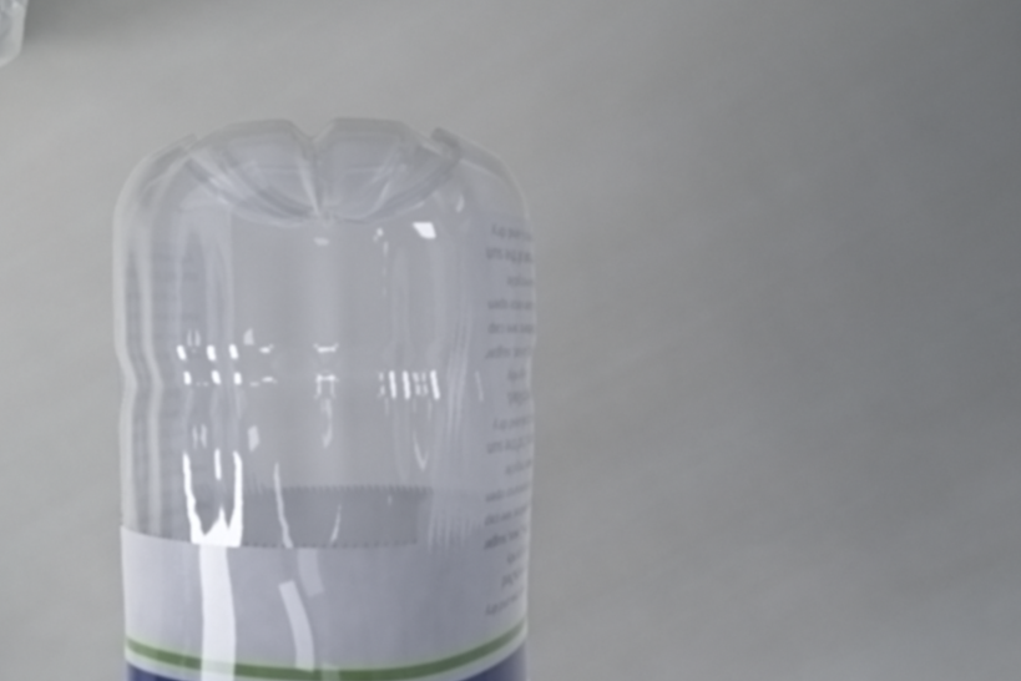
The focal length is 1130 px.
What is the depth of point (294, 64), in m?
0.232
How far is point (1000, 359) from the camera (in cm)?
26.4
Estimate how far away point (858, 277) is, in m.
0.255
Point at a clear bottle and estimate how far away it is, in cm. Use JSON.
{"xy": [359, 312], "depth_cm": 13.9}
